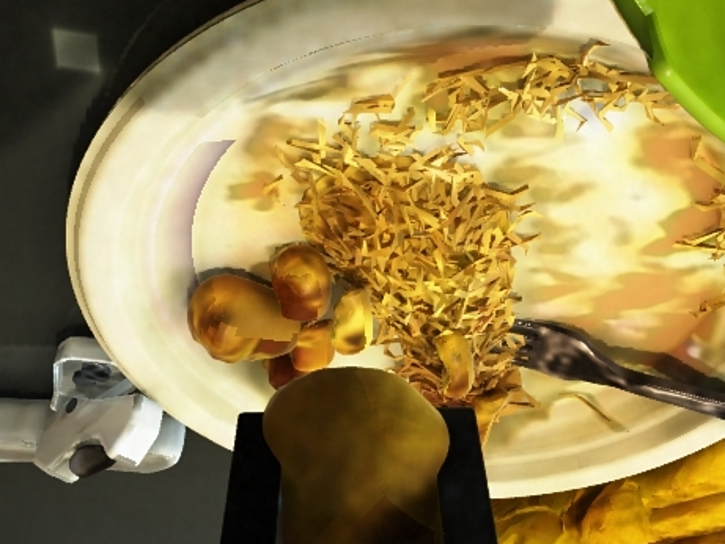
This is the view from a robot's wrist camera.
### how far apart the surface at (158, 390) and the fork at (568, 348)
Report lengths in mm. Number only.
135

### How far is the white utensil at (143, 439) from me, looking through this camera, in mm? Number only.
317

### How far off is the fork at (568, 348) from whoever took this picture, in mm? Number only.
310

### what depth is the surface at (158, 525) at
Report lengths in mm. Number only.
441

